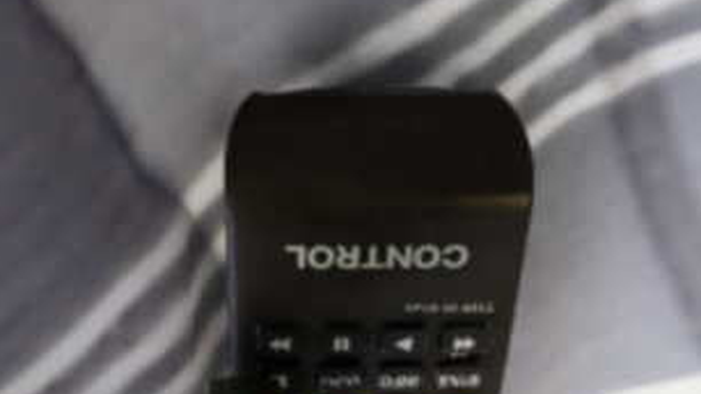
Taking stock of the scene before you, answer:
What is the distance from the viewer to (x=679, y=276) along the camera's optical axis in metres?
0.184

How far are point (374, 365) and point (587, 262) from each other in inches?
2.17

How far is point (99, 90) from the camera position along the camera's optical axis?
0.438 ft

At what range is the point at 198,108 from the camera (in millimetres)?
142

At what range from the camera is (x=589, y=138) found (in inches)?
6.65

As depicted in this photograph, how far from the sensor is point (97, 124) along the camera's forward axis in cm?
13.5

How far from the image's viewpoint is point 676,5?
0.157m

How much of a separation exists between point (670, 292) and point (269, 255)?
8.7cm

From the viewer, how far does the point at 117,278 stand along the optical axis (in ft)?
0.482

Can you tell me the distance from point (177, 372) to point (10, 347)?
0.028 metres

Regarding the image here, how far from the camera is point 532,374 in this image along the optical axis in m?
0.190

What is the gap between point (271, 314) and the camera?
0.458 ft

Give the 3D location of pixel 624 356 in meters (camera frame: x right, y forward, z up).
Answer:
(0.052, 0.193, -0.031)

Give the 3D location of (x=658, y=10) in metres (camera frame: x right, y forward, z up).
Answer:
(0.046, 0.158, 0.028)

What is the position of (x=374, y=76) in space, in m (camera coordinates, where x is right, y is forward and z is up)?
(0.003, 0.151, 0.018)
